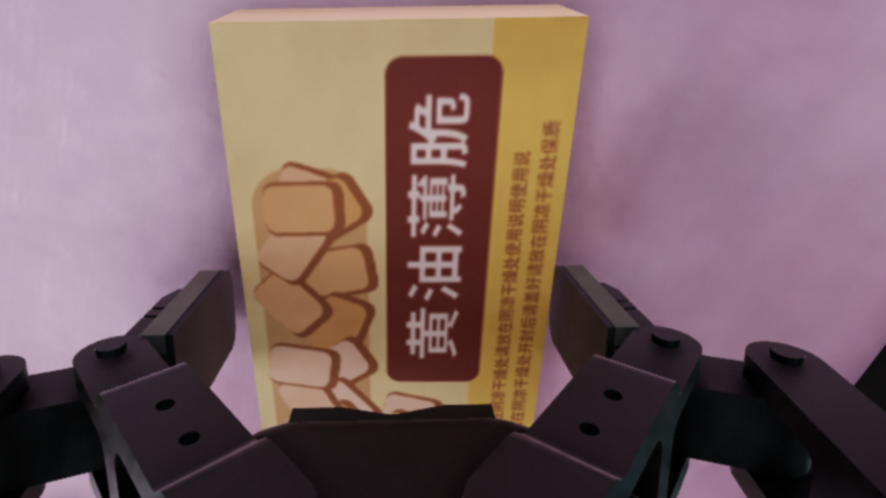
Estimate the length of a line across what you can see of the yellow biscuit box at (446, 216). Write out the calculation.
Real size ≈ 7.2 cm
Edges: (234, 219), (562, 215)
Apparent size = √((562 − 234)² + (219 − 215)²) = 328 px
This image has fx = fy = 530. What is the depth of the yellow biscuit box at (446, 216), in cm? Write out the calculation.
Depth = focal length × real size ÷ apparent size = 530 × 7.2 ÷ 328 = 11.6 cm
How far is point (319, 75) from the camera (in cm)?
10.4
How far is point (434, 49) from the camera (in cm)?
10.3
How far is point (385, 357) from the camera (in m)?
0.133
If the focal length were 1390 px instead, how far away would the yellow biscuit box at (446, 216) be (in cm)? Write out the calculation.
Depth = focal length × real size ÷ apparent size = 1390 × 7.2 ÷ 328 = 30.5 cm
